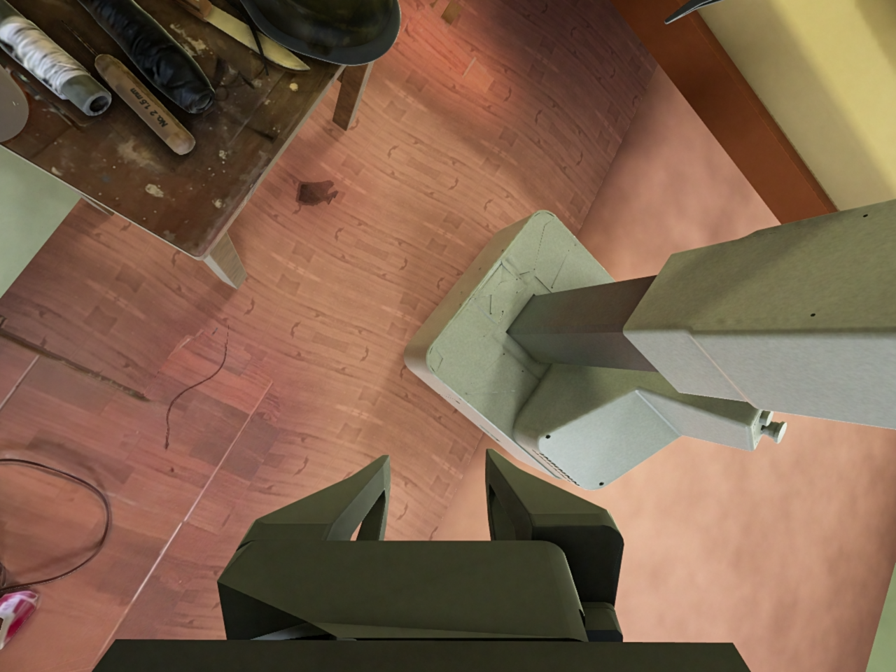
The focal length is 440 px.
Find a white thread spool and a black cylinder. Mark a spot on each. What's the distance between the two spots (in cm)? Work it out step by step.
White thread spool: pixel (66, 75), depth ≈ 34.7 cm
Black cylinder: pixel (128, 33), depth ≈ 35.7 cm
Offset across the image ≈ 5.7 cm
Depth offset = 35.7 - 34.7 = 1.0 cm
Total distance = √(offset across the image² + depth offset²) = √(5.7² + 1.0²) = 5.8 cm
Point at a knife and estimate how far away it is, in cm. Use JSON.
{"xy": [208, 14], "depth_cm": 40.4}
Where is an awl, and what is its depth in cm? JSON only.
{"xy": [129, 81], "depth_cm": 36.9}
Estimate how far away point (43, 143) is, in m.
0.365
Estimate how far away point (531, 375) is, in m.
1.059
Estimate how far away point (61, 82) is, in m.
0.348
